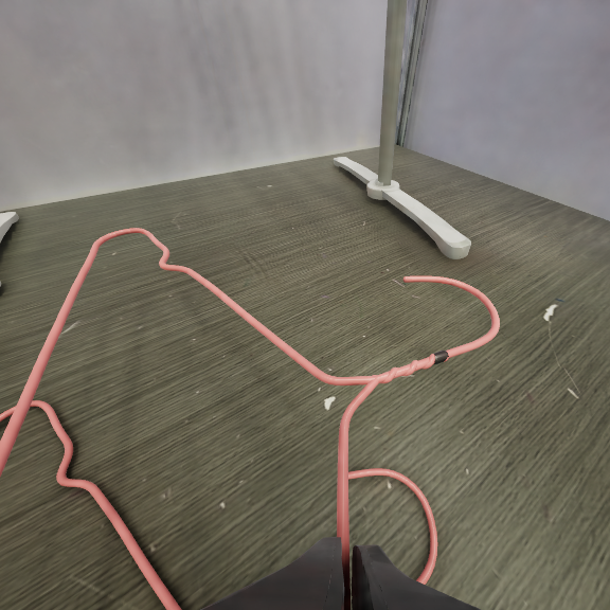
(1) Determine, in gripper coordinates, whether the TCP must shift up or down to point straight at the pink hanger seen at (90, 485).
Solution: down
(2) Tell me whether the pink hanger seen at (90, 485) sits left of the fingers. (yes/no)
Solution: yes
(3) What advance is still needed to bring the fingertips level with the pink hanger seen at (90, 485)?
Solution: roughly 0.069 meters
